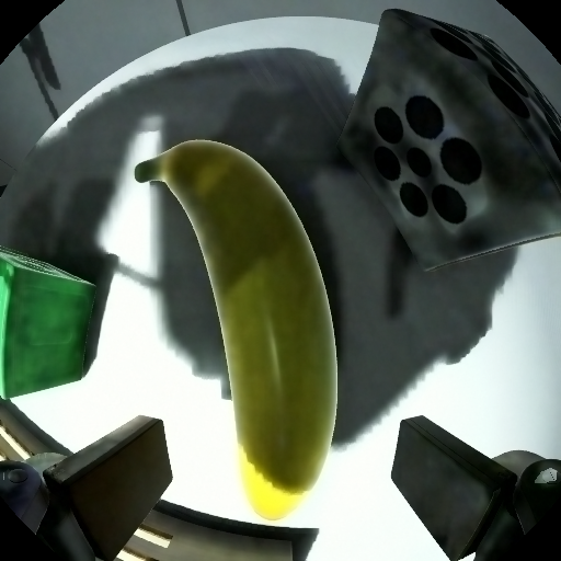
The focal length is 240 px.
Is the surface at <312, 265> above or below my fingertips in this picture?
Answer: In the picture, the surface at <312, 265> is above the fingertips.
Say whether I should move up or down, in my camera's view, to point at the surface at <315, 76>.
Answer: Go up.
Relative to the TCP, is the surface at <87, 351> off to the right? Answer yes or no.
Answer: no
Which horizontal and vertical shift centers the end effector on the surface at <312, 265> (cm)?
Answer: Move the gripper 0.9 cm right and 5.3 cm up.
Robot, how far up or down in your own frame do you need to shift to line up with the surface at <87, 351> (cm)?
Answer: Move 1.5 cm up.
